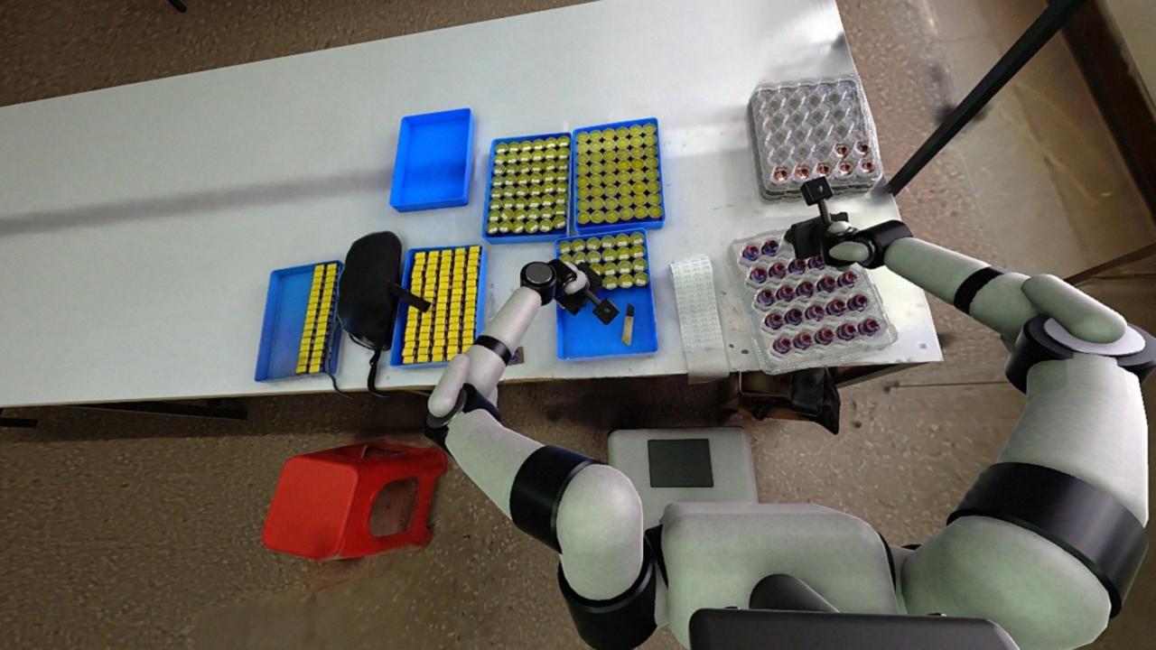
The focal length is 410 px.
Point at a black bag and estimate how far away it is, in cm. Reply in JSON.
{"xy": [373, 281], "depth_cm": 101.6}
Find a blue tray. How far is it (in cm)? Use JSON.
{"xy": [405, 282], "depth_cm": 105.6}
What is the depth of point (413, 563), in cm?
158.0
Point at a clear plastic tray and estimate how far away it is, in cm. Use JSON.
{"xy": [780, 360], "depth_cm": 83.7}
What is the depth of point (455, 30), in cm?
135.9
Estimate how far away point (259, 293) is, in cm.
116.7
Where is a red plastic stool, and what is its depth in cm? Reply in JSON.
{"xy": [312, 490], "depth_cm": 124.5}
